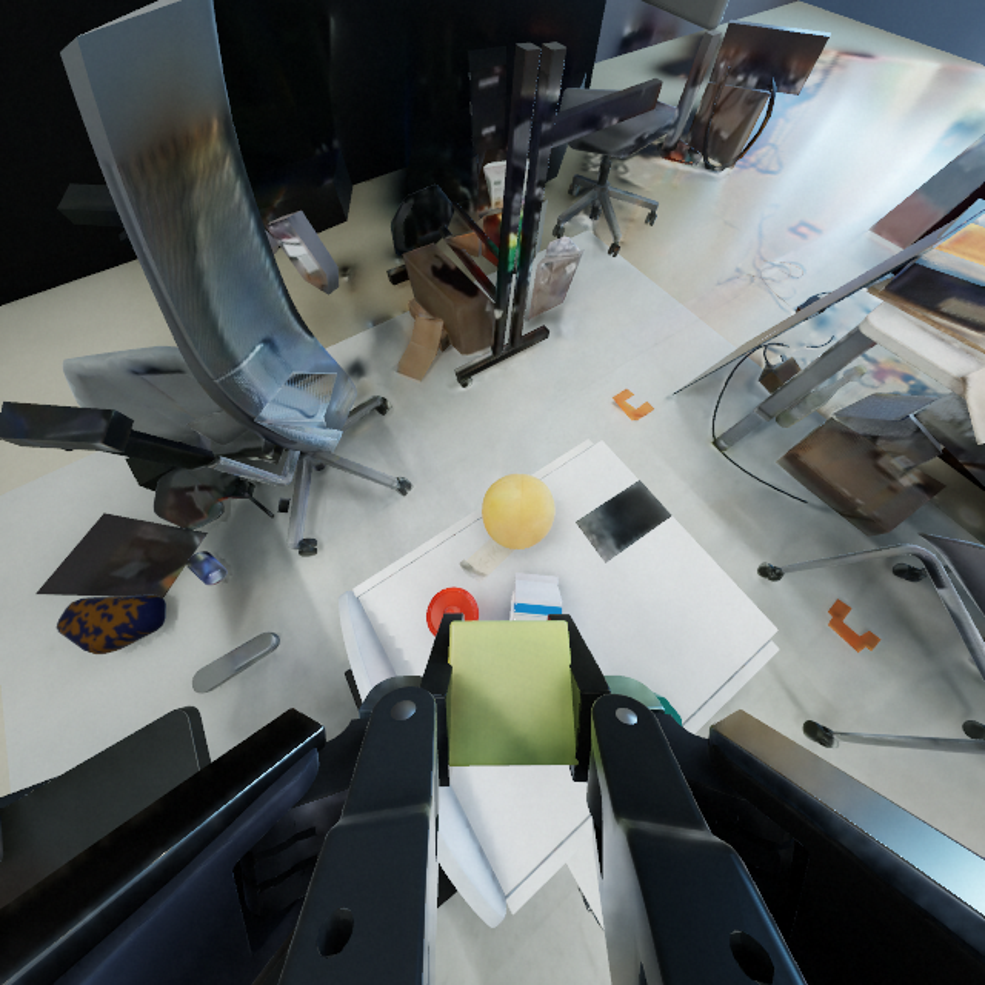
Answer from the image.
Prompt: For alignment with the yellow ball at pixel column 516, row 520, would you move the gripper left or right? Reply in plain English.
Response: To grasp the yellow ball at pixel column 516, row 520, the jaws have to slide right.

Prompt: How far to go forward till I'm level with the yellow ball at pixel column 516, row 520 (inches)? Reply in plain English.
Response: Along the tool axis, the yellow ball at pixel column 516, row 520 sits beyond the tool tip by 6.0 in.

